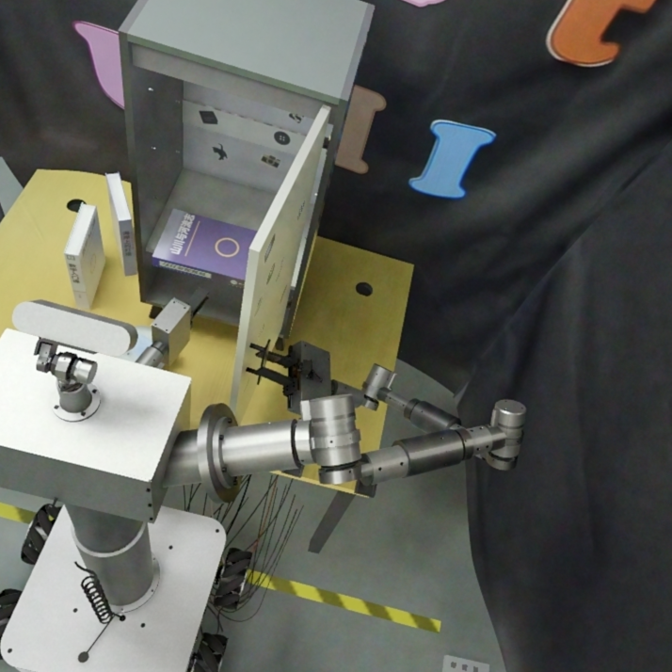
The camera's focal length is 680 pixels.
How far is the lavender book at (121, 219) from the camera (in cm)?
196.0
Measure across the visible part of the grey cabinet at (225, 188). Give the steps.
Physical size ≈ 40.7 cm
Edges: (129, 164), (321, 213)
Apparent size = √((321 - 129)² + (213 - 164)²) = 198 px
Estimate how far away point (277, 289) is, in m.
1.436
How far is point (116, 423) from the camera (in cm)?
103.8
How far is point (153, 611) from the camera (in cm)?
194.6
